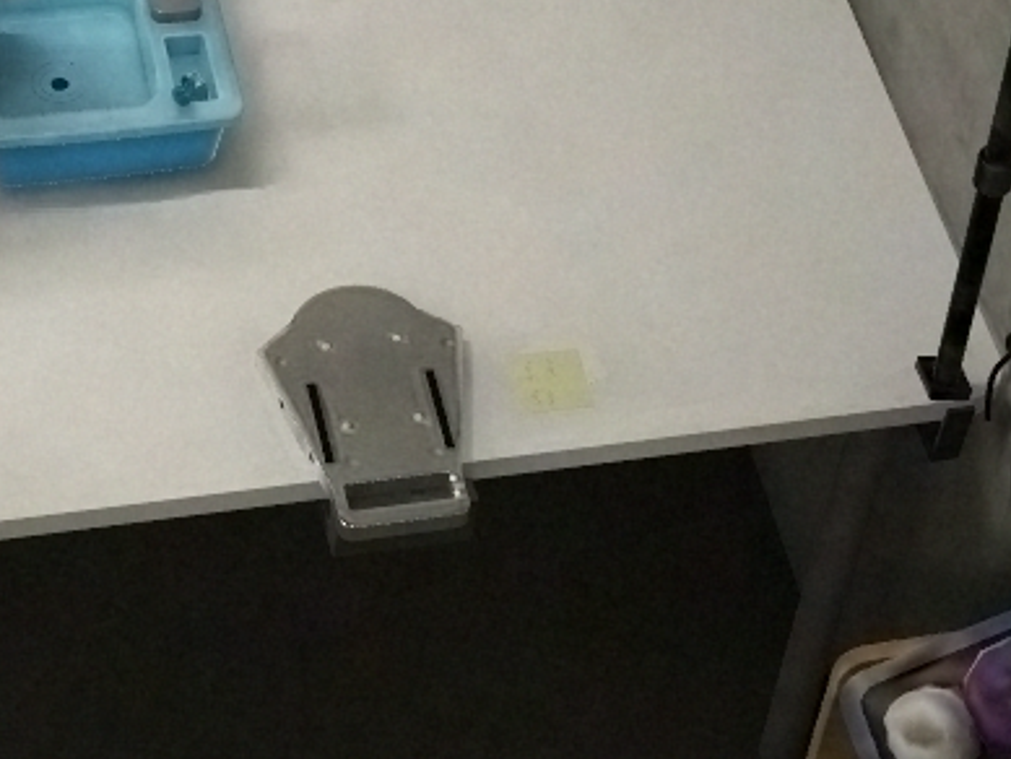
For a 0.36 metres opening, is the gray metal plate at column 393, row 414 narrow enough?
Yes.
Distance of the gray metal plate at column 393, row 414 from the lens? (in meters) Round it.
~2.8 metres.
